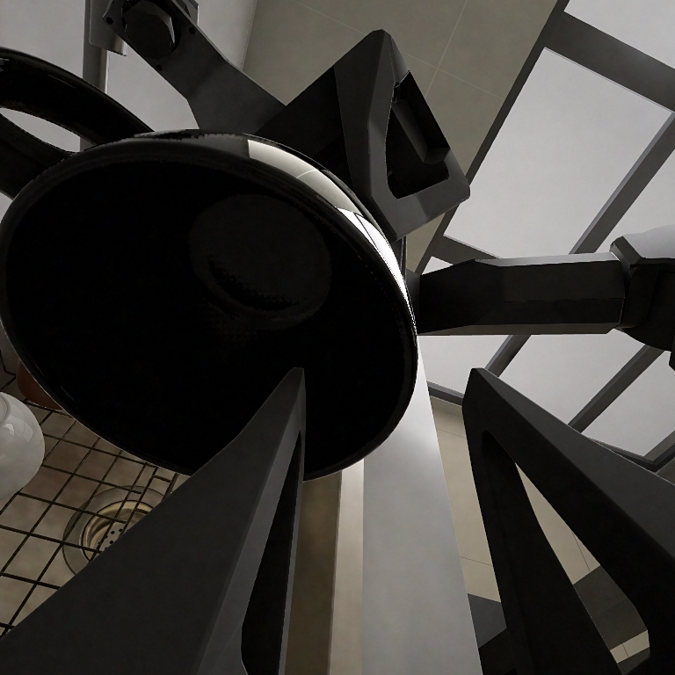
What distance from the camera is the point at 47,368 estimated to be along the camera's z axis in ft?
0.377

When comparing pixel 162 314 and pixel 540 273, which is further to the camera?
pixel 540 273

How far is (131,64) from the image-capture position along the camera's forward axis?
0.686 metres

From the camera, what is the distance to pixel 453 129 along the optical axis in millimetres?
1366

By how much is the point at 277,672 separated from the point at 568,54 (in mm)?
1653

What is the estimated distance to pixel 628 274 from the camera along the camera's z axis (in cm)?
43.6

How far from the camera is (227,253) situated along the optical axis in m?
0.151

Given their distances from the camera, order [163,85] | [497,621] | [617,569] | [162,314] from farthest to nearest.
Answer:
[497,621], [163,85], [162,314], [617,569]

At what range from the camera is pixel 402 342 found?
9.4 centimetres

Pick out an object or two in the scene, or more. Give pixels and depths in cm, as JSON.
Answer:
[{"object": "dark wire sink rack", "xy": [174, 477], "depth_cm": 33.3}]

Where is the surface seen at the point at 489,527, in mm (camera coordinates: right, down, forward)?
(33, 41, 89)

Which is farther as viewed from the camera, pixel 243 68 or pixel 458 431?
pixel 458 431

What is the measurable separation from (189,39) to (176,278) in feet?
0.322

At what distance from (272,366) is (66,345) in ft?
0.226

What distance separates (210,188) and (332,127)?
5.8 cm

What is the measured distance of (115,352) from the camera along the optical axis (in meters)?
0.137

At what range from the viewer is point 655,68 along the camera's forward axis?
1254mm

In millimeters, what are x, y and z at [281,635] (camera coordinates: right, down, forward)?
(-10, 54, 74)
